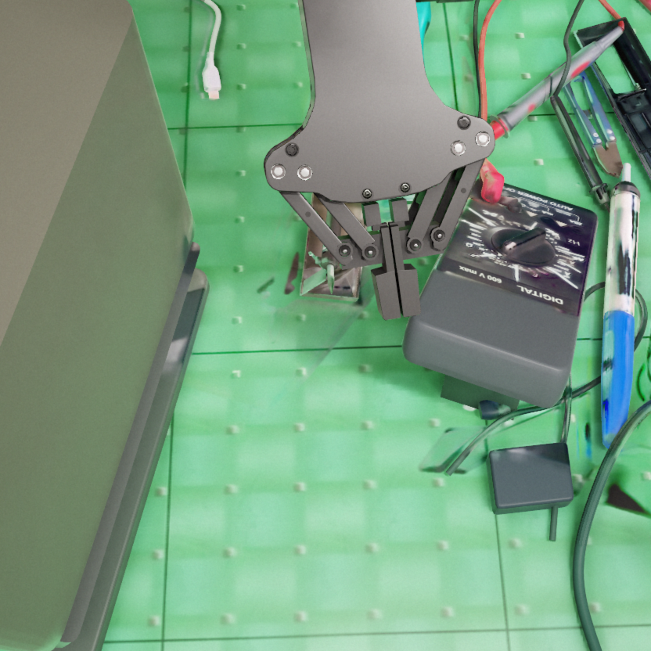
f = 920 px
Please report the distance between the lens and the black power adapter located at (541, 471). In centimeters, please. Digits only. 52.3
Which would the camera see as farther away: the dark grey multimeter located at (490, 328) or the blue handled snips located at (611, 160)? blue handled snips
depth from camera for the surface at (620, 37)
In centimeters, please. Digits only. 65.2
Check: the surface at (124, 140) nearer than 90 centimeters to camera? yep
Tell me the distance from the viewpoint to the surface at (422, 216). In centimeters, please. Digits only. 36.4
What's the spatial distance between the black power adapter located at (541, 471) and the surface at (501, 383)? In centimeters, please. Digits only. 10.4
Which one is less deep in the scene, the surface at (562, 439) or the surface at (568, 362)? surface at (568, 362)
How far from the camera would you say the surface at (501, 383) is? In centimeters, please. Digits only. 44.3
